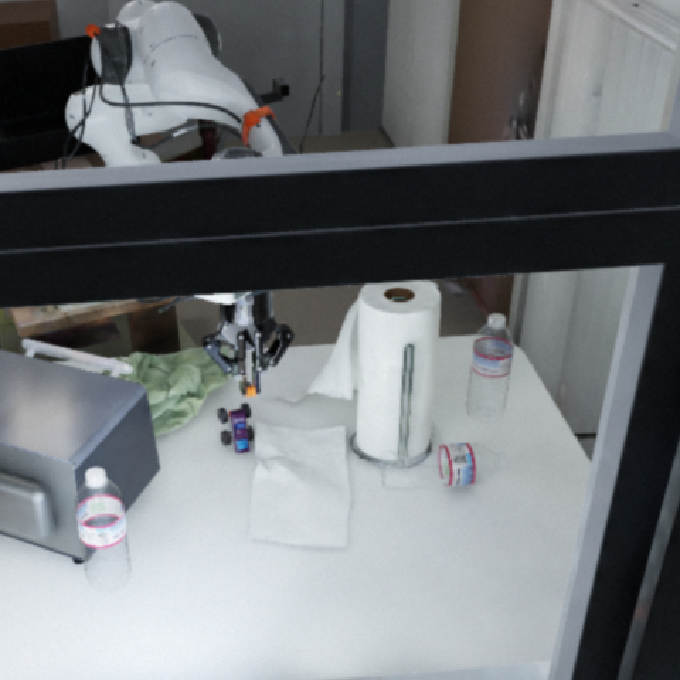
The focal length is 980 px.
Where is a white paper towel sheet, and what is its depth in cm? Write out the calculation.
Position in the image: (299, 476)
Endpoints: (252, 481), (349, 488)
Size in the image = sqrt((349 - 252)^2 + (488 - 481)^2) = 97 px
Actual size ≈ 15.4 cm
Distance = focal length * actual size / size in the image = 980 * 15.4 / 97 = 155.6 cm
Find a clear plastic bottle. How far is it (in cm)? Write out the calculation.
Position in the image: (459, 468)
Endpoints: (379, 471), (505, 460)
Size in the image = sqrt((505 - 379)^2 + (471 - 460)^2) = 126 px
Actual size ≈ 19.6 cm
Distance = focal length * actual size / size in the image = 980 * 19.6 / 126 = 152.4 cm
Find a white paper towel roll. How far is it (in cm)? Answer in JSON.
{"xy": [371, 367], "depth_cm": 151.0}
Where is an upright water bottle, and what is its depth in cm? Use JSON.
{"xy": [492, 374], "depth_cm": 161.1}
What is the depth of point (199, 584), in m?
1.38
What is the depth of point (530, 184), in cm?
67.8
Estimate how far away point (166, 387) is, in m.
1.73
